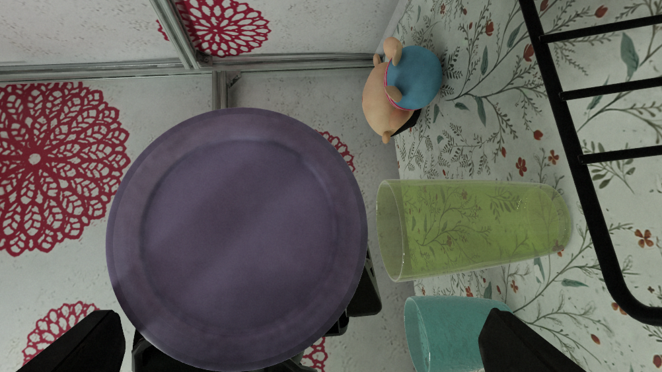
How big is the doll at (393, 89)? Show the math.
Real size ≈ 14.5 cm
Endpoints: (369, 125), (424, 47)
Size in the image = √((424 − 369)² + (125 − 47)²) = 95 px
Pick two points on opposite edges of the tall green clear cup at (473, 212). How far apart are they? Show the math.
Real size ≈ 7.3 cm
Endpoints: (473, 179), (473, 270)
Size in the image = 270 − 179 = 91 px
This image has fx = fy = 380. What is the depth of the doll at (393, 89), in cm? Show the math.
Distance from the camera = focal length × real size ÷ size in the image = 380 × 14.5 ÷ 95 = 58.0 cm
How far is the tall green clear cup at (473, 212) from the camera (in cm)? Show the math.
Distance from the camera = focal length × real size ÷ size in the image = 380 × 7.3 ÷ 91 = 30.5 cm
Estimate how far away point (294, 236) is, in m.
0.093
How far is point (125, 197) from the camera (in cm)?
8.9
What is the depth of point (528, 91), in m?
0.350
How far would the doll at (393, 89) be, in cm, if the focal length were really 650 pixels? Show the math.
Distance from the camera = focal length × real size ÷ size in the image = 650 × 14.5 ÷ 95 = 99.2 cm
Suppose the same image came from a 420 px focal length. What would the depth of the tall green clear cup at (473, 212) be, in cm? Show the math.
Distance from the camera = focal length × real size ÷ size in the image = 420 × 7.3 ÷ 91 = 33.7 cm
